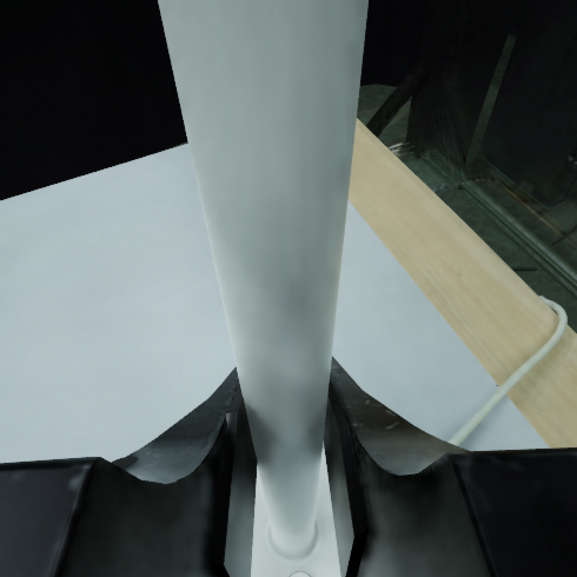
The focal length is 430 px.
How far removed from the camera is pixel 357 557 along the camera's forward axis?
3.49 inches

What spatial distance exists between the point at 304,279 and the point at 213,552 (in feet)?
0.17

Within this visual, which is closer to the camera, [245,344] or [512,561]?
[512,561]

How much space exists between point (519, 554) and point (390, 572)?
0.04m

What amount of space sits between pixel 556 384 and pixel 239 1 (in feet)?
1.21

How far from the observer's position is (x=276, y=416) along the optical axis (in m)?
0.10

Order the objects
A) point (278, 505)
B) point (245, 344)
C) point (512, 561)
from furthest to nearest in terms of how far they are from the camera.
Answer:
point (278, 505)
point (245, 344)
point (512, 561)

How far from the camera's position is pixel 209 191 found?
0.176 feet

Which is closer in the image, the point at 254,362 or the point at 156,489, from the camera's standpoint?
the point at 156,489

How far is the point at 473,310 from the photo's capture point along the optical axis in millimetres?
368

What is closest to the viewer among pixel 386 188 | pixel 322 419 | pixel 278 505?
pixel 322 419

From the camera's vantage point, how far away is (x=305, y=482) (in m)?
0.13

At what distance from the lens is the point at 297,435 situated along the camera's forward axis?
4.08 inches

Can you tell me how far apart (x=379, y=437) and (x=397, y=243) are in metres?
0.36

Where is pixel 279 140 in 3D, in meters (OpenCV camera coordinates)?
(-0.001, -0.015, 0.045)

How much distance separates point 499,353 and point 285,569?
0.23 metres

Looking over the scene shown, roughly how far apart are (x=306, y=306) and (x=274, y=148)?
0.03 m

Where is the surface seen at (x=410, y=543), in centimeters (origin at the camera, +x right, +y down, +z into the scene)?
(1.4, 2.9, 4.9)

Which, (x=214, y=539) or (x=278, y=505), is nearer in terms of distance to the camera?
(x=214, y=539)

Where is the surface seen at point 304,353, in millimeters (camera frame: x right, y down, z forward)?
(3, 12, 77)

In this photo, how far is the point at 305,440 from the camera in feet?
0.36

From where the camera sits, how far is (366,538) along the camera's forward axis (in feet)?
0.26

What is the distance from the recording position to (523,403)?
1.041 ft
